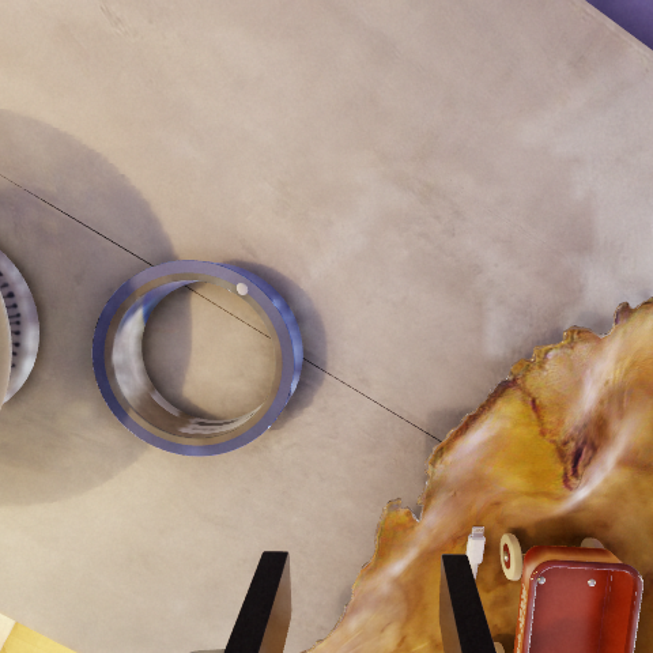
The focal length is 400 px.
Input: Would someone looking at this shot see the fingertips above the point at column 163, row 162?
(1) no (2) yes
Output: 1
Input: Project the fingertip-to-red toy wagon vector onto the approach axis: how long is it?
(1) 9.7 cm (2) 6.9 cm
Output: 2
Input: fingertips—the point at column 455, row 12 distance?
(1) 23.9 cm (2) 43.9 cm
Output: 1
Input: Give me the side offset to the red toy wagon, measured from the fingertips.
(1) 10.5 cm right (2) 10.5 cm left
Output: 1
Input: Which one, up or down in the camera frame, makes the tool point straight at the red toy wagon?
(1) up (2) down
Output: 2
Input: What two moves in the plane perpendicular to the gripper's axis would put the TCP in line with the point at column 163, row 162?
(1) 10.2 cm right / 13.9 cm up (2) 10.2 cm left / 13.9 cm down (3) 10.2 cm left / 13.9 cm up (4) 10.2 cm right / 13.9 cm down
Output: 3
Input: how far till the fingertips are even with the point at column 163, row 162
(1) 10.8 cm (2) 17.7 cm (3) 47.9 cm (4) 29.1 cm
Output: 1
